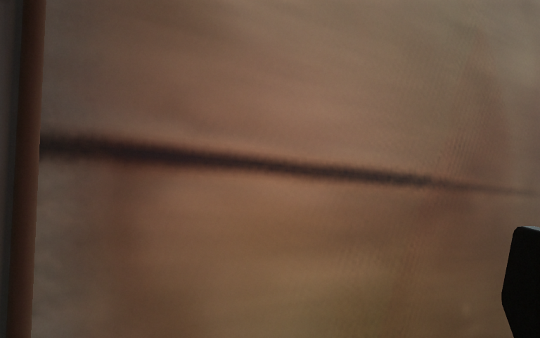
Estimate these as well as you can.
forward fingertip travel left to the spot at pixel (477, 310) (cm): 2
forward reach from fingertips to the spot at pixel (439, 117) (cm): 3
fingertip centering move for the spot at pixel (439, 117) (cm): right: 4 and up: 1
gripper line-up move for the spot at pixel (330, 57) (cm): right: 2 and up: 3
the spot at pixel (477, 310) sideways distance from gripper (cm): right: 5
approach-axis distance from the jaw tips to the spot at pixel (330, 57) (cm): 2
